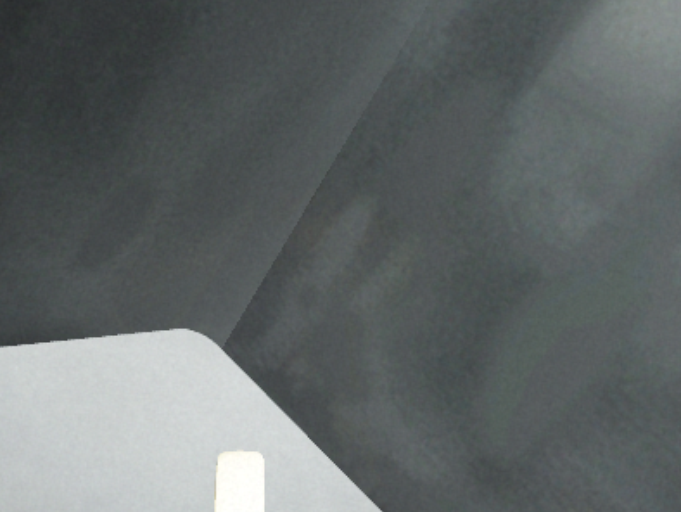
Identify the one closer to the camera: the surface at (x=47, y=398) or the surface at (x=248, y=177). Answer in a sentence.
The surface at (x=47, y=398) is closer.
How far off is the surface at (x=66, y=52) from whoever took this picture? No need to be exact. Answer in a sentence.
The depth is 30 inches.
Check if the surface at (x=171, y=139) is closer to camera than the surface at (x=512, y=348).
Yep.
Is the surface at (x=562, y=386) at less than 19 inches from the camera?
Nope.
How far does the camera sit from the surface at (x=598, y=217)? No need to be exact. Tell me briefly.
43 inches.
